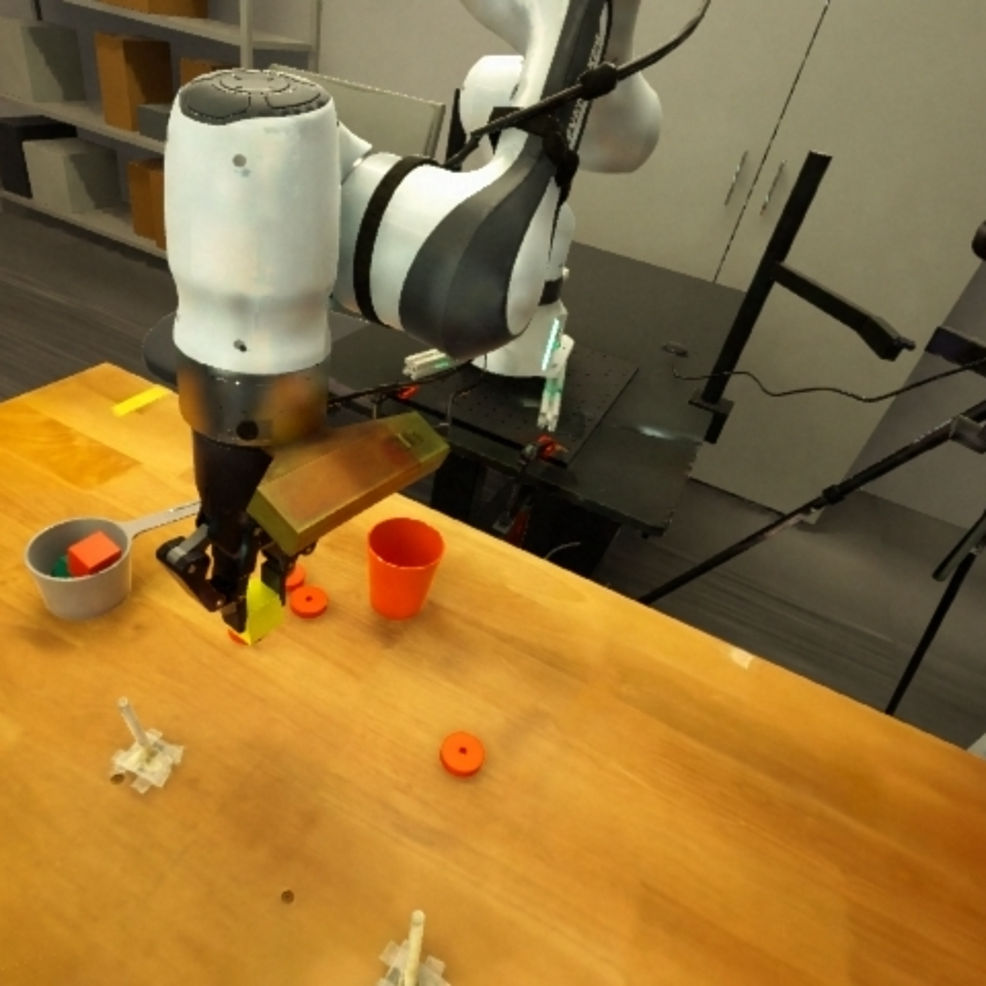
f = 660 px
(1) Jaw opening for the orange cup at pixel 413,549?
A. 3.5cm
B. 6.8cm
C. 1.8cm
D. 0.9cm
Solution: B.
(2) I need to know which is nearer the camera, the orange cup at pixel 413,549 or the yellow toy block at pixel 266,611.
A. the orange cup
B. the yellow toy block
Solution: B.
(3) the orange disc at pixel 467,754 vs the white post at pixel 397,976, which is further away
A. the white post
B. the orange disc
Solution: B.
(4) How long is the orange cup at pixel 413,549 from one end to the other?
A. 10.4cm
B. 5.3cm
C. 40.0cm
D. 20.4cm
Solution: A.
